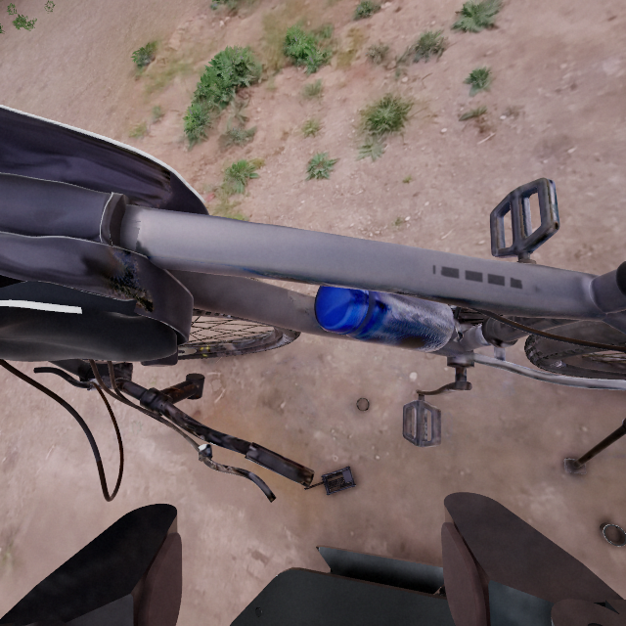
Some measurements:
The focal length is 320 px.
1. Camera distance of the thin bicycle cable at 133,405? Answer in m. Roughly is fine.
Around 0.46m
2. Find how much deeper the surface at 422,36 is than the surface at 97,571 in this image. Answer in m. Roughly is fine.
Around 1.06m
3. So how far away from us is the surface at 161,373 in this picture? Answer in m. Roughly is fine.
Around 1.12m
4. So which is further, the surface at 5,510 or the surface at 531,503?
The surface at 5,510
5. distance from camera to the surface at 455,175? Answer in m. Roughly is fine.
Around 0.97m
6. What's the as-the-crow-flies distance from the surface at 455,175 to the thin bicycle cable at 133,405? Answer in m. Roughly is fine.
Around 1.02m
